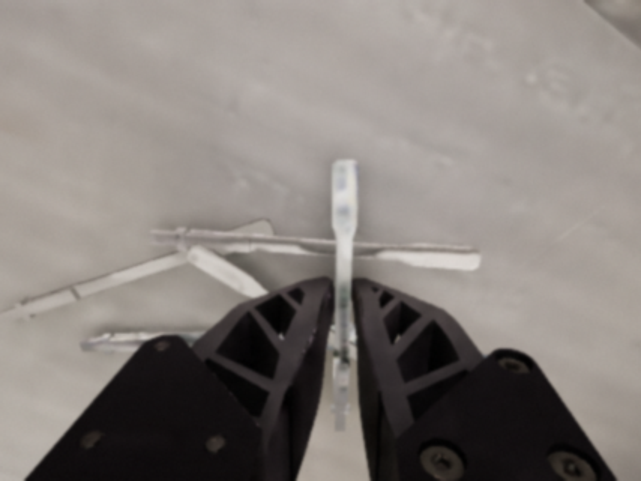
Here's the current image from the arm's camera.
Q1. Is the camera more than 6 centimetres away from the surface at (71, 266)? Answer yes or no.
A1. yes

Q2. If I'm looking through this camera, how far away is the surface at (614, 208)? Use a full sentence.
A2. The surface at (614, 208) appears at a camera distance of 11.2 centimetres.

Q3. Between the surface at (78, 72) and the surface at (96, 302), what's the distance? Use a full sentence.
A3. The surface at (78, 72) and the surface at (96, 302) are 7.5 centimetres apart.

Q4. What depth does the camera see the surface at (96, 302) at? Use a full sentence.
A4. The surface at (96, 302) sits 14.0 centimetres from the camera.

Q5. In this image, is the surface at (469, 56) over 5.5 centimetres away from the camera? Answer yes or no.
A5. yes

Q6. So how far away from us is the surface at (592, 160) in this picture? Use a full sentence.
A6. From the viewpoint of this photo, the surface at (592, 160) is 10.8 centimetres away.

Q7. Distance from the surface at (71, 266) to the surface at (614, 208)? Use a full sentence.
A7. The straight-line distance between the surface at (614, 208) and the surface at (71, 266) is 17.6 centimetres.

